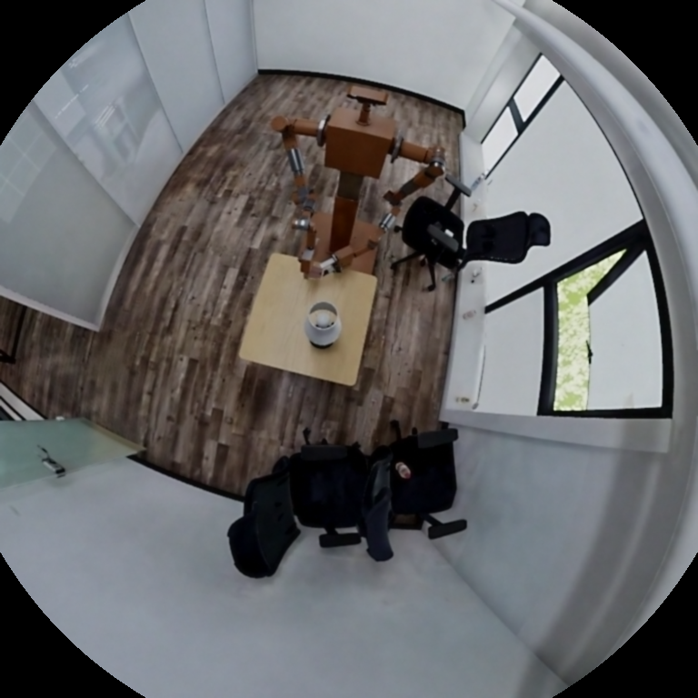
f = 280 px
How far is the door located at <87, 454> from where the picture was taken in inches? No need to be exact. Say it as you would aloud.
forty-seven inches
What depth does the camera see the black office chair located at <513, 227> at in inches? No need to be exact. Say it as you would aloud.
sixty-four inches
Out of the table lamp located at <327, 331> and the spot at pixel <388, 263>, which is closer in?
the table lamp located at <327, 331>
Need depth of the spot at pixel <270, 610> from the camera. [inches] No need to be exact. Say it as you would aloud.
twenty-nine inches
Give me the range from the camera to the spot at pixel <252, 485>. [inches] No need to be exact. Say it as you would aloud.
forty inches
is the spot at pixel <535, 495> further away than 24 inches from cam
yes
Estimate the camera's range to the spot at pixel <375, 343>. [inches] No need to be exact. Say it as you would aloud.
eighty-six inches
